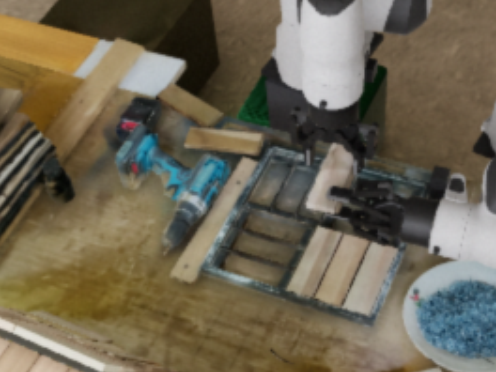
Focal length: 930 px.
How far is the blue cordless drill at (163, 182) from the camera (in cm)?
171.1
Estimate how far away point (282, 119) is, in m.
1.94
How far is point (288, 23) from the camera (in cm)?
174.1
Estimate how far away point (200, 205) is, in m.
1.64
